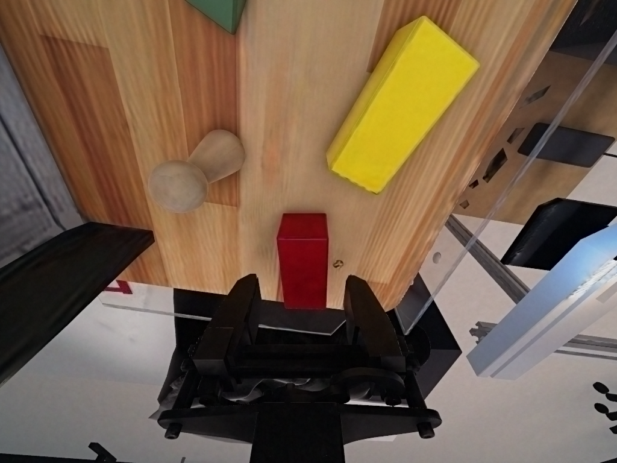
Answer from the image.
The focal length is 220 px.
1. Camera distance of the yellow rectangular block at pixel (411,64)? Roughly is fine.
about 8 cm
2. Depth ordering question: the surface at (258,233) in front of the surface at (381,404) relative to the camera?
yep
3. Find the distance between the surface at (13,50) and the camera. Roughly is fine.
about 11 cm
